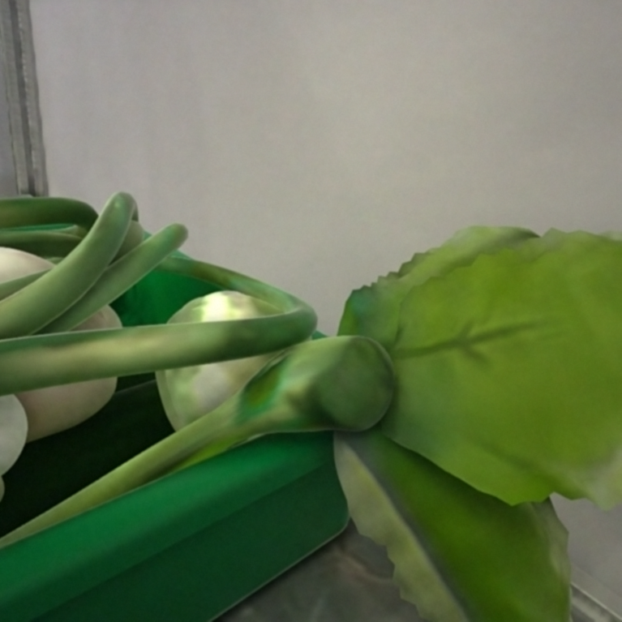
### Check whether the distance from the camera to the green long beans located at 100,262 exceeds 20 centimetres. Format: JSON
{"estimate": false}

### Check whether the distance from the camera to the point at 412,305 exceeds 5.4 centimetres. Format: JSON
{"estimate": true}

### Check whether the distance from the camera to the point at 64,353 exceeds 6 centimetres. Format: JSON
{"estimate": true}

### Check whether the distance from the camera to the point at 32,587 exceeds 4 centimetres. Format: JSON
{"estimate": true}

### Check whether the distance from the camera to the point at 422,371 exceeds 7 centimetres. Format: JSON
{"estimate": true}

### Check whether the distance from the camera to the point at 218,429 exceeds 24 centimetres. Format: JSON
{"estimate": false}

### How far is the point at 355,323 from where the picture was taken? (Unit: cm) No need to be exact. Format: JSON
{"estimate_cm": 13}

